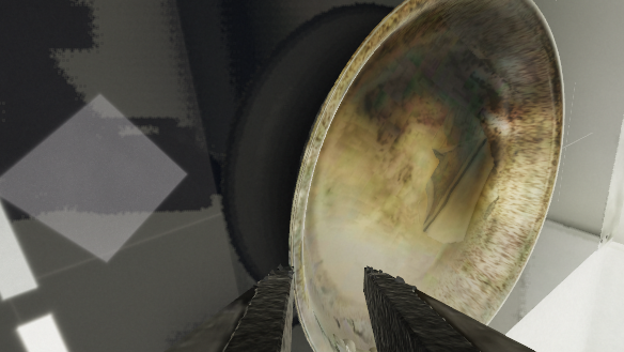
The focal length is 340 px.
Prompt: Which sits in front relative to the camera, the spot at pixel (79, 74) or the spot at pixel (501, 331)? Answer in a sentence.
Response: That would be the spot at pixel (79, 74).

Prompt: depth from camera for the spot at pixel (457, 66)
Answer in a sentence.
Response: It's about 19.6 centimeters away.

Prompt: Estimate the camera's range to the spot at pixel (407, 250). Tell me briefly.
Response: Approximately 21.4 centimeters.

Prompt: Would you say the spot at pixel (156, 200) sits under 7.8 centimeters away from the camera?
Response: no

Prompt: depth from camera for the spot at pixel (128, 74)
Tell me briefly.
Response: 10.9 centimeters.

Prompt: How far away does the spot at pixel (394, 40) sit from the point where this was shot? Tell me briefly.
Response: Depth: 15.7 centimeters.

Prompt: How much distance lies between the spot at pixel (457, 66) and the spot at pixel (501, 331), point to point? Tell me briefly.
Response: Estimated: 27.1 centimeters.

